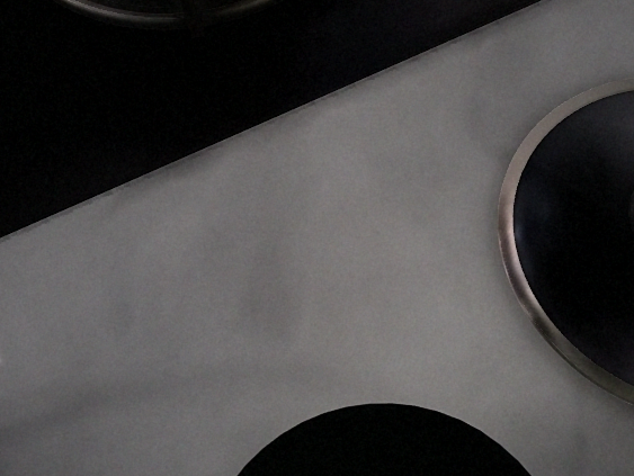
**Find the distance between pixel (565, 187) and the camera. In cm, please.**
roughly 38.5 cm

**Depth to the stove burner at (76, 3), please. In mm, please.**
roughly 455 mm

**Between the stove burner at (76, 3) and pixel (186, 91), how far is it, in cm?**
roughly 8.7 cm

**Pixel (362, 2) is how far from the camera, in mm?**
roughly 456 mm

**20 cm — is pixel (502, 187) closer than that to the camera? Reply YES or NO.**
NO

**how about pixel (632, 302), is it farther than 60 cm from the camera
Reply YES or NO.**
NO

